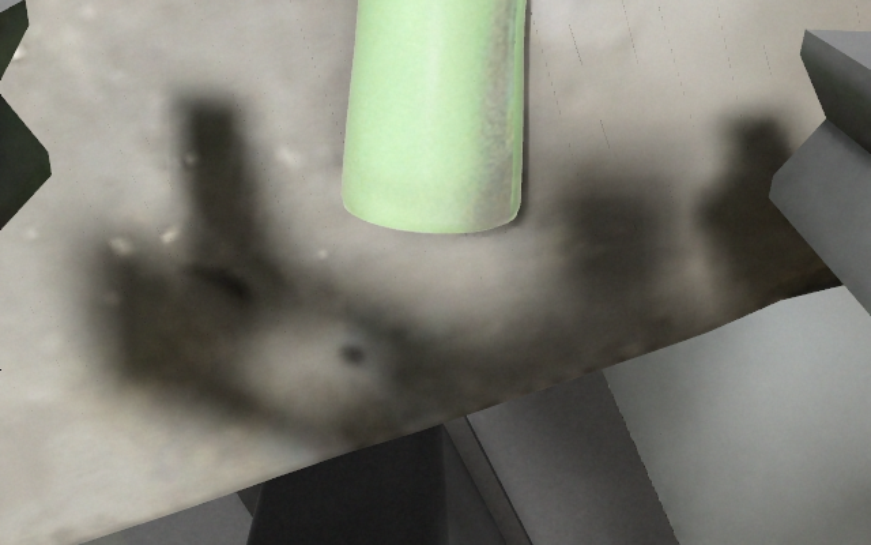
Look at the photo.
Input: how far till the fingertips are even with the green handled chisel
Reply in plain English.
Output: Looks like 1.1 in.
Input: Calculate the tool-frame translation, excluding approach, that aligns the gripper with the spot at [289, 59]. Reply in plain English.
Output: To center the spot at [289, 59] on the tool axis, the gripper moves 0.9 in to the left and 0.5 in down.
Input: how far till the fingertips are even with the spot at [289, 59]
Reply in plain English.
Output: Looks like 2.2 in.
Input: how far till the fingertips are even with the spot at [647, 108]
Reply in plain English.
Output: Looks like 2.2 in.
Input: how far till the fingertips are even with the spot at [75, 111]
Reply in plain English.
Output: Looks like 2.1 in.
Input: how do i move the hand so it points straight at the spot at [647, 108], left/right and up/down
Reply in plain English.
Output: Translate 1.7 in to the right and 0.9 in down.
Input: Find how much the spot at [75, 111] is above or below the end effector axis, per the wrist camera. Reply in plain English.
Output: Approximately 0.9 in down.
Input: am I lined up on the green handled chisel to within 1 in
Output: Yes.
